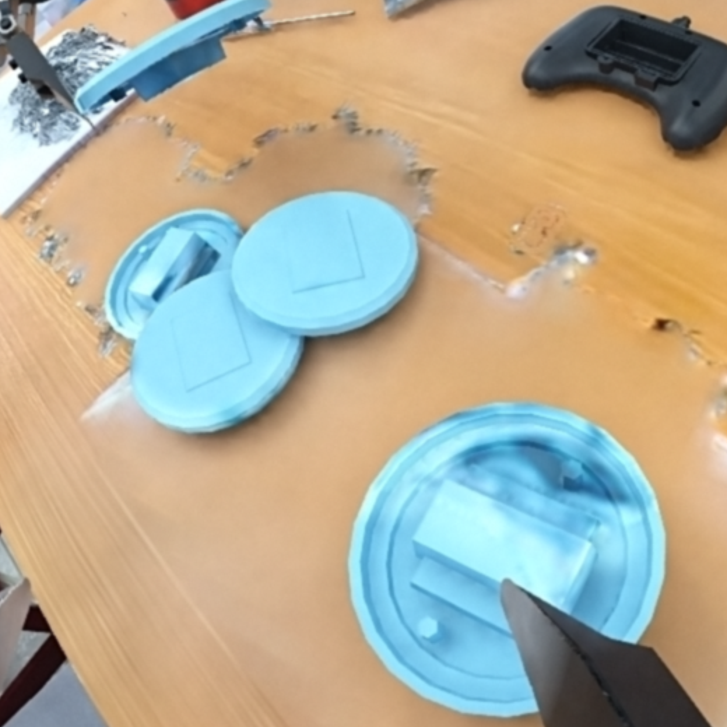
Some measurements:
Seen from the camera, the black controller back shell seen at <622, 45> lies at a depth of 34.1 cm.
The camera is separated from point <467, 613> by 17.3 cm.
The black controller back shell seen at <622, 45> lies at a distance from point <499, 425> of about 27.0 cm.
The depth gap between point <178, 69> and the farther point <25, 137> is 29.1 cm.
